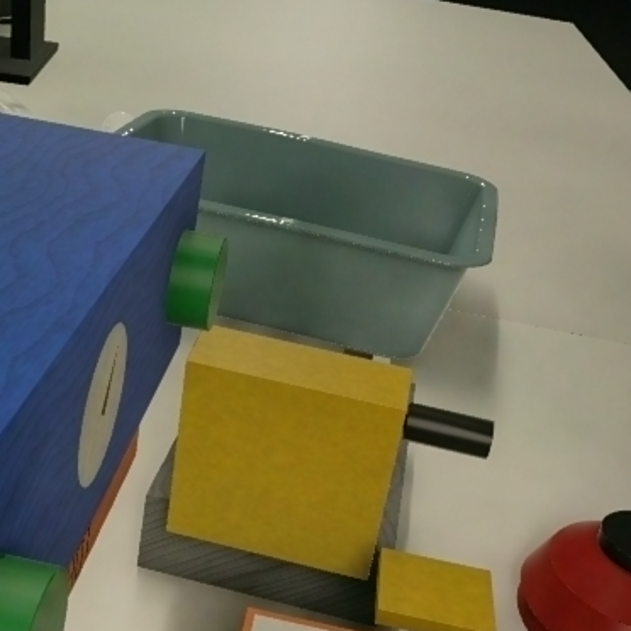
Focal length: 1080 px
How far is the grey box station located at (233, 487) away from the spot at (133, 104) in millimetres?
916
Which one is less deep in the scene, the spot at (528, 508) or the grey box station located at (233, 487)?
grey box station located at (233, 487)
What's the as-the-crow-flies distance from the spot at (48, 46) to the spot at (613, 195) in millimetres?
777
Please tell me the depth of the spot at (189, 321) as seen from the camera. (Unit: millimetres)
329
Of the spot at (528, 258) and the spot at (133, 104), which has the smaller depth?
spot at (528, 258)
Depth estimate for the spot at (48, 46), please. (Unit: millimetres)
1465
